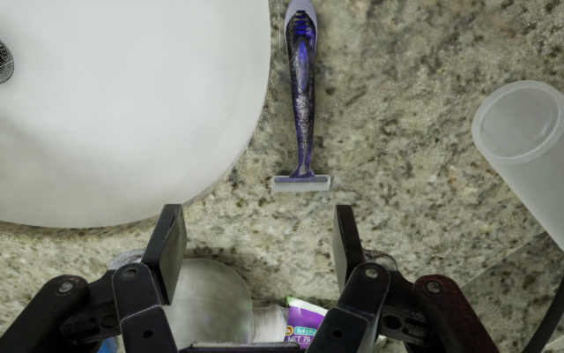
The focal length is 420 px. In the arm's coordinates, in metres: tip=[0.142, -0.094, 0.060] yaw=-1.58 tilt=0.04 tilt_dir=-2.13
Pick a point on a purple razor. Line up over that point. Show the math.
Purple razor: at (303, 11)
Going straight down, the gripper lands at: (262, 109)
Offset right in the picture ~ 0.025 m
Offset up in the picture ~ 0.064 m
Picture right, in the arm's axes = (cos(yaw), sin(yaw)) = (cos(-1.58), sin(-1.58)) = (-0.009, -1.000)
Picture up, in the arm's axes = (-sin(yaw), cos(yaw)) = (1.000, -0.009)
Move = offset right * picture right + offset up * picture up = 0.025 * (-0.009, -1.000) + 0.064 * (1.000, -0.009) = (0.064, -0.026) m
Goal = tip + move = (0.142, -0.094) + (0.064, -0.026) = (0.206, -0.120) m
Length of the move = sqrt(0.064**2 + (-0.026)**2) = 0.069 m
Already lined up (within 0.02 m)? 0.069 >= 0.02, so no
